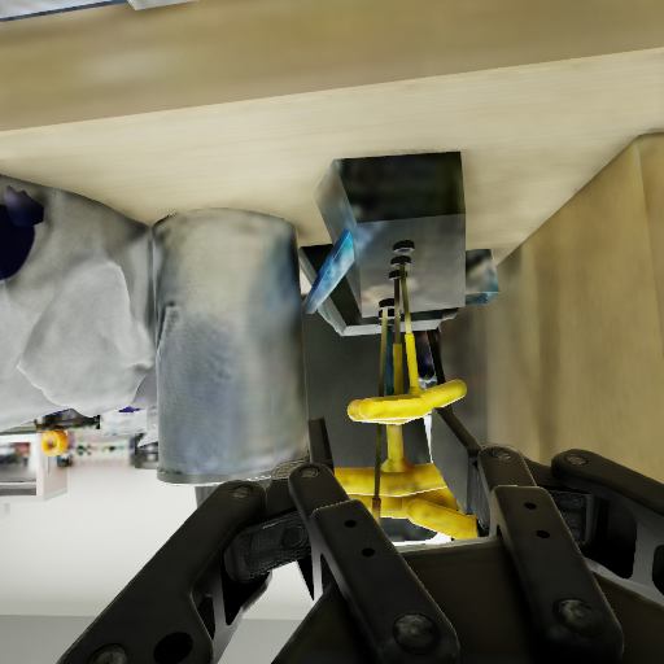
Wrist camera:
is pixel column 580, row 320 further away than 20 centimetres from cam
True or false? True.
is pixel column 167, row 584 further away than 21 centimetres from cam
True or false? False.
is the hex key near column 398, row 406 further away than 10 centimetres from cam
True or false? True.
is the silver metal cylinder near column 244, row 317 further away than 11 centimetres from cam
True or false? True.
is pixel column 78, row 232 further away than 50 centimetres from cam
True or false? False.
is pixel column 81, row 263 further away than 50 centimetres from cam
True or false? False.
